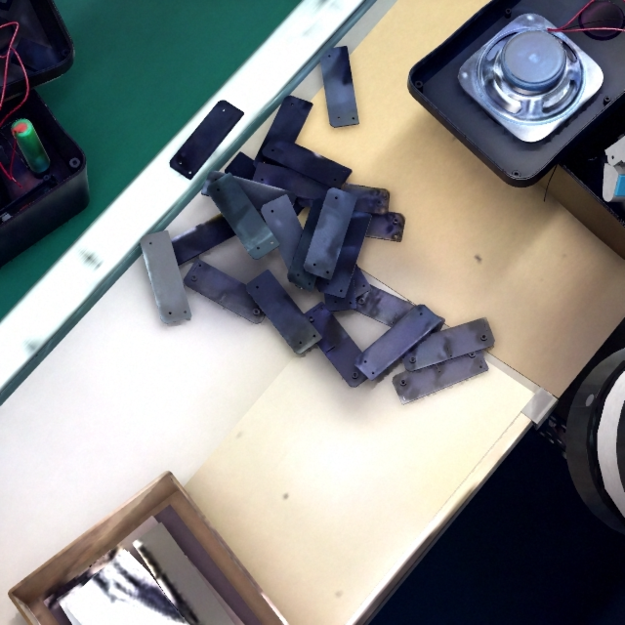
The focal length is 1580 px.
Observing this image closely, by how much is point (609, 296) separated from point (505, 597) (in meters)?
0.758

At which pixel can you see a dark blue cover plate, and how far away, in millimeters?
(322,173), 1463 millimeters

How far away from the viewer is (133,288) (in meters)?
1.458

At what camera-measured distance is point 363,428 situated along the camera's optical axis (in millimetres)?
1400

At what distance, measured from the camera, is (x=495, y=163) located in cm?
134.8

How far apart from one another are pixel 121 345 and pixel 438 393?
29.2 cm

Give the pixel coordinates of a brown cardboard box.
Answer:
(131, 516)

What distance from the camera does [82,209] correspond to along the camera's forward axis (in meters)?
1.488

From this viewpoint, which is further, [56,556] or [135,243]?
[135,243]

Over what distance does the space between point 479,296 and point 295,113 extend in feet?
0.822

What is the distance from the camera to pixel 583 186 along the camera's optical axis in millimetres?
1371

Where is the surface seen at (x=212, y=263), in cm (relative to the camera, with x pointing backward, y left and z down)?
(-146.2, 9.3, -4.6)

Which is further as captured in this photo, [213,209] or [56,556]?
[213,209]

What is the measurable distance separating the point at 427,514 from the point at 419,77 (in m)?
0.386

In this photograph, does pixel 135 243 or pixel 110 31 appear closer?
pixel 135 243

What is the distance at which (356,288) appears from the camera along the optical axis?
1434mm

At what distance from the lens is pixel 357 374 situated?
1411 mm

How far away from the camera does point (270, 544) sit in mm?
1370

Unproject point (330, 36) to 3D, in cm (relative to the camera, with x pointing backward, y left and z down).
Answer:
(-151.1, -1.7, -26.4)
